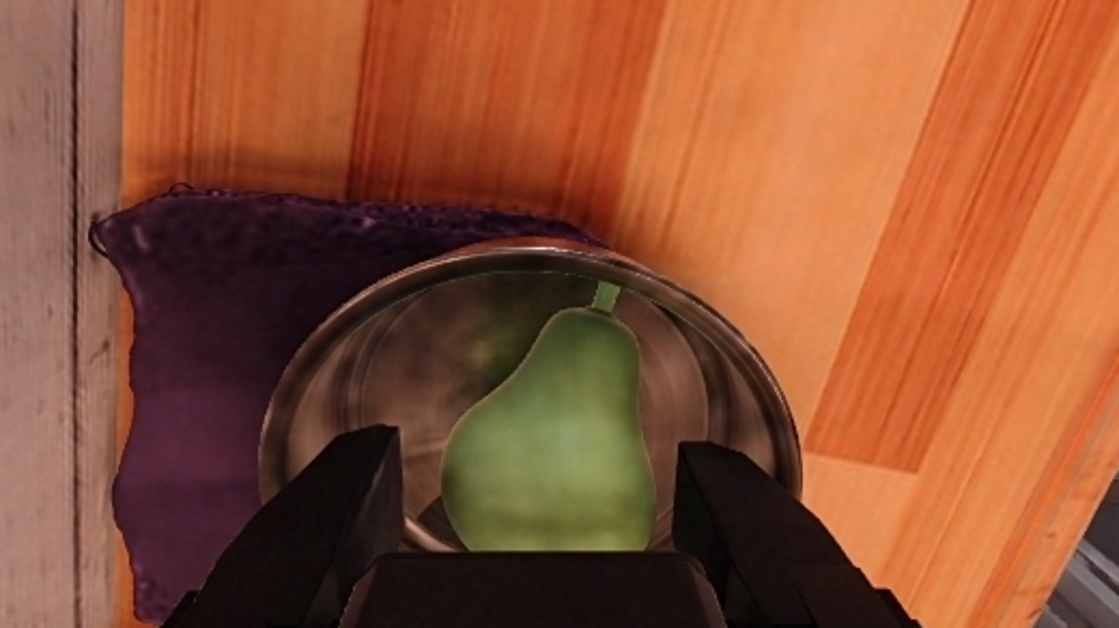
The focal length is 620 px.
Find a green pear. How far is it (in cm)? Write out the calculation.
Position in the image: (584, 463)
Edges: (462, 416), (638, 416)
Size in the image = 638 − 462 = 176 px
Physical size ≈ 3.2 cm
Distance from the camera = focal length × physical size / size in the image = 620 × 3.2 / 176 = 11.3 cm
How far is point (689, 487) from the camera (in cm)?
10.5
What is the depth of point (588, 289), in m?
0.13
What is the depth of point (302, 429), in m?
0.12
